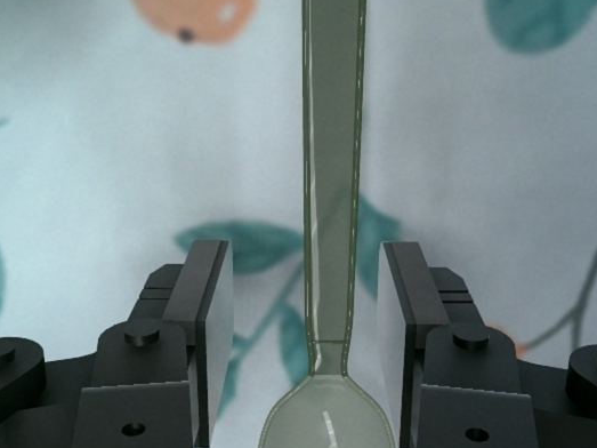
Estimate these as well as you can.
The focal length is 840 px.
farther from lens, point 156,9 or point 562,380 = point 156,9
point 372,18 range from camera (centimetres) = 15.9
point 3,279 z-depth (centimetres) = 17.9
